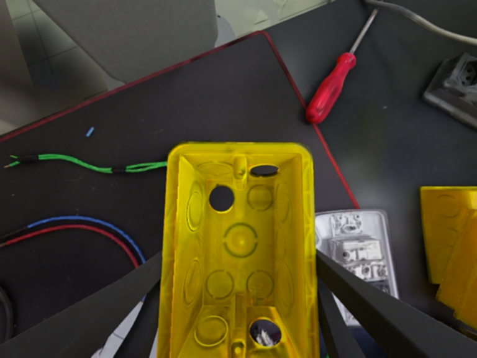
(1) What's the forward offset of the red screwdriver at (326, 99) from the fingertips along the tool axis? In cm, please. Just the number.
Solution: 15.3
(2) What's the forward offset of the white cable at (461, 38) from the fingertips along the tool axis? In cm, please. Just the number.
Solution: 16.2
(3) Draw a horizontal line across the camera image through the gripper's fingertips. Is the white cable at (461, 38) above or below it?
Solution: above
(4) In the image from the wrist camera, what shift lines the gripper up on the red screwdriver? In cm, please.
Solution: right by 9.9 and up by 8.3
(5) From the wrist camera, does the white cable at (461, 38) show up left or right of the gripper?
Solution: right
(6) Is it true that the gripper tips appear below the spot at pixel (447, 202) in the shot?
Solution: yes
